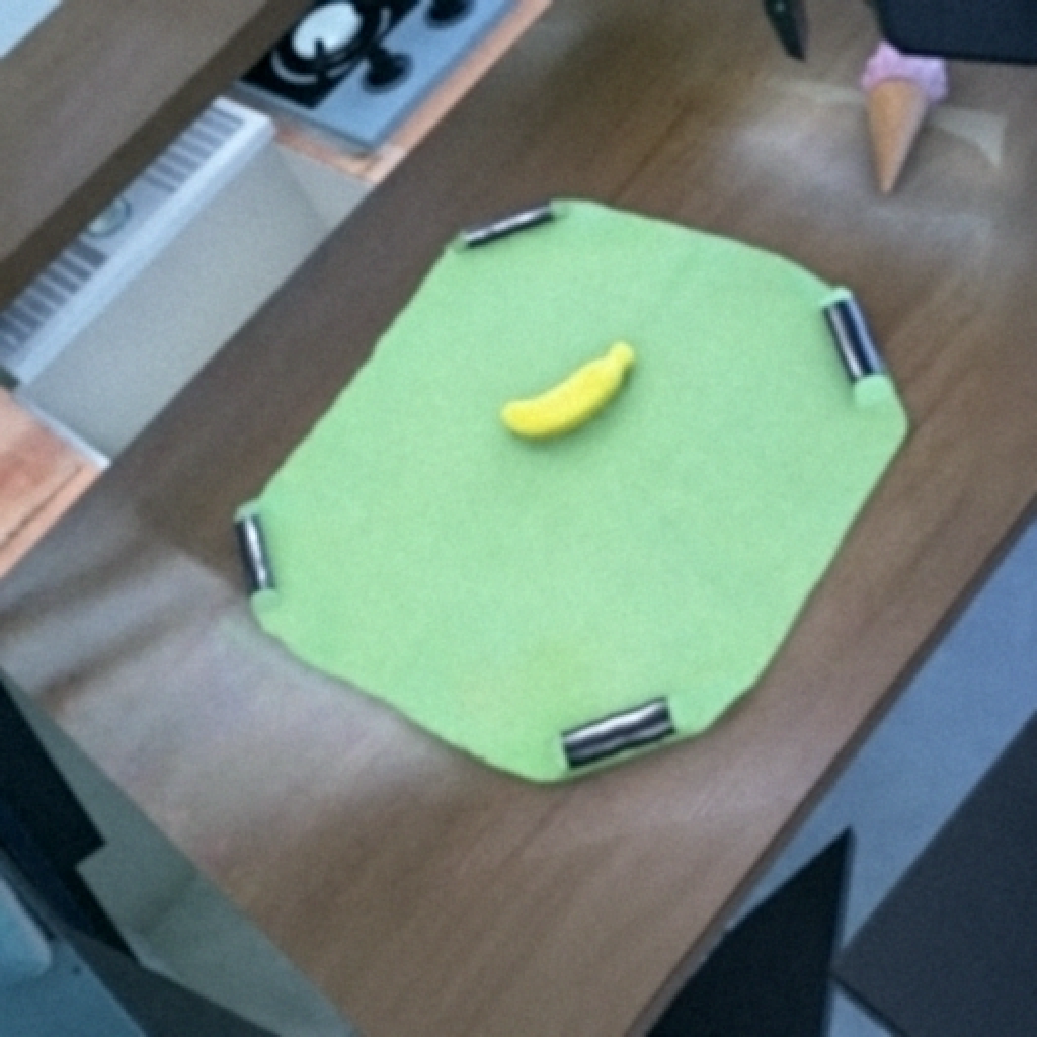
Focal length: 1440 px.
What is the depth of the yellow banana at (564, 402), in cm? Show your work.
True size ≈ 6.5 cm
Edge pixels: (513, 431), (625, 369)
Size in pixels = √((625 − 513)² + (431 − 369)²) = 128 px
Distance = focal length × true size / size in pixels = 1440 × 6.5 / 128 = 73.1 cm
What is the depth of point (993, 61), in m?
0.358
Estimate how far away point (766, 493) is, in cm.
66.4
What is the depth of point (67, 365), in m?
0.967
